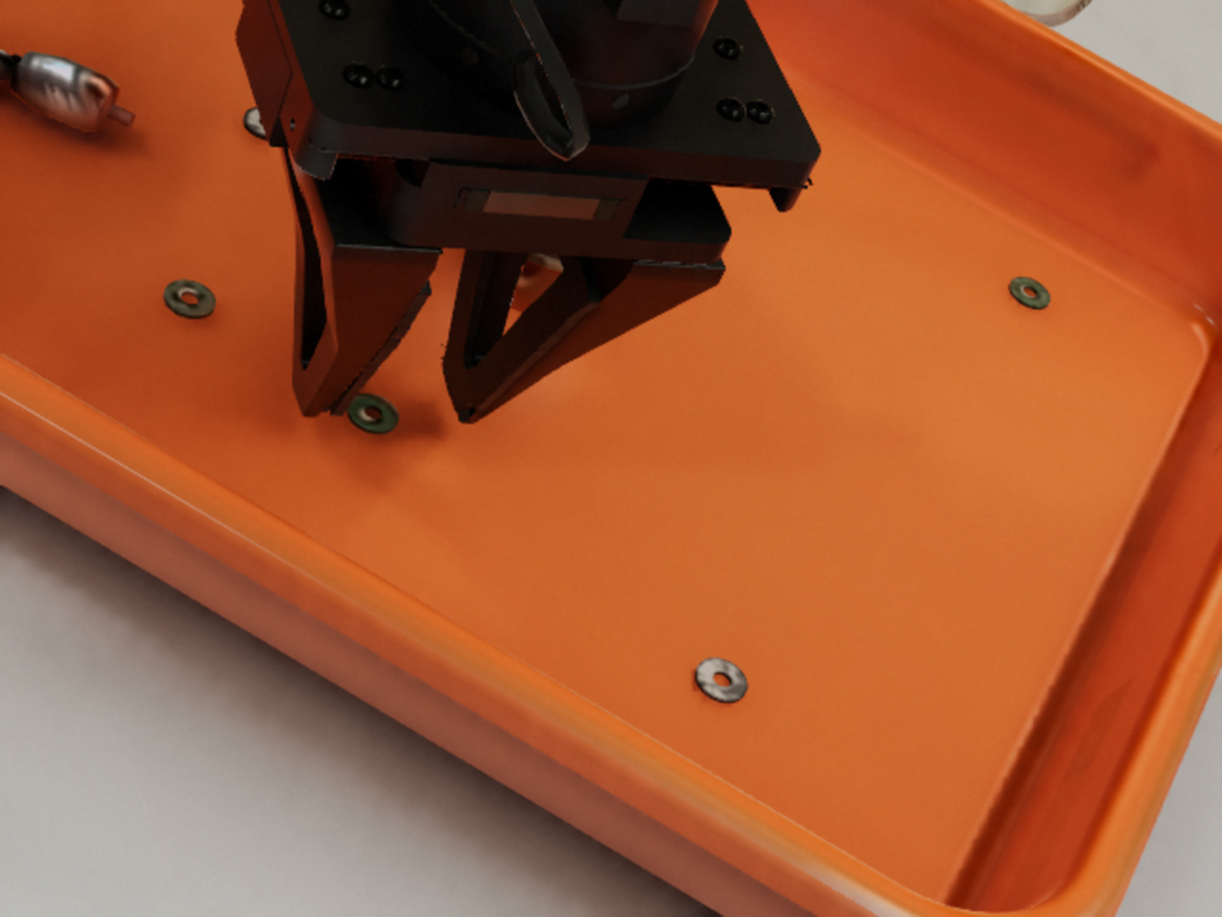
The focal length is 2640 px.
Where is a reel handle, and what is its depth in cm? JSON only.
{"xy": [44, 92], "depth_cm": 59.2}
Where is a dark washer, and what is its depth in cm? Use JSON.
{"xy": [209, 306], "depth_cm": 57.2}
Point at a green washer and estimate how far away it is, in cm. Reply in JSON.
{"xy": [371, 425], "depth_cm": 56.3}
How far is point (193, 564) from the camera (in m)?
0.502
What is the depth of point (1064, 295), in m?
0.684
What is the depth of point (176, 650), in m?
0.508
